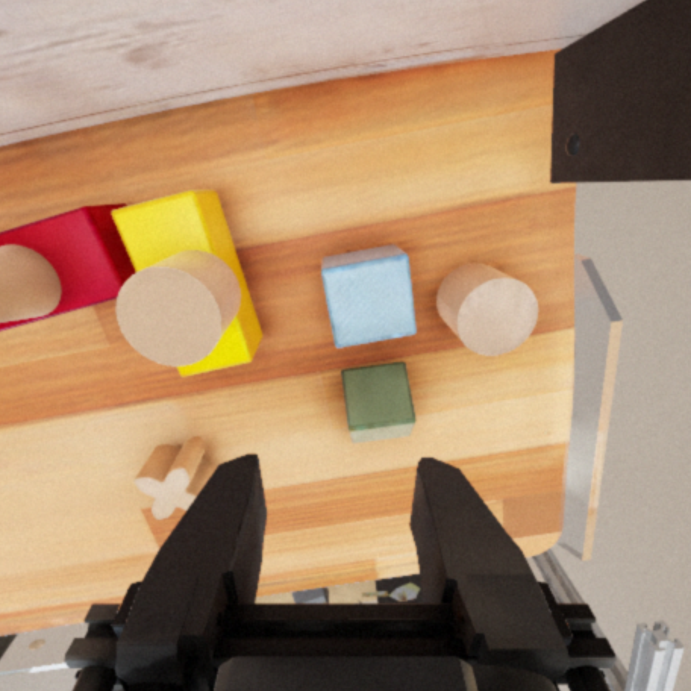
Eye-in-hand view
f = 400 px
Q: Which of the two, the green triangular block at <382, 391> or the spot at pixel <341, 100>, is further from the camera?
A) the spot at pixel <341, 100>
B) the green triangular block at <382, 391>
A: B) the green triangular block at <382, 391>
Q: What distance is the wooden cylinder at <196, 315> from the camera at?
A) 2.0 inches
B) 0.9 inches
C) 9.5 inches
D) 4.4 inches
A: D) 4.4 inches
Q: What's the z-distance of the blue cube at <358, 300> from the camera?
A) 1.6 inches
B) 3.0 inches
C) 5.6 inches
A: C) 5.6 inches
